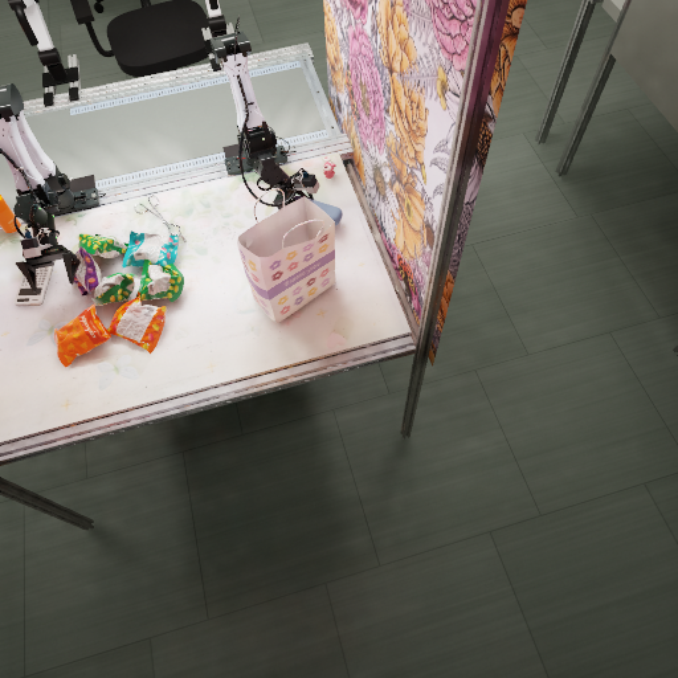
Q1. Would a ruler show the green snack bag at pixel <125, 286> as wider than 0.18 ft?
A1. Yes

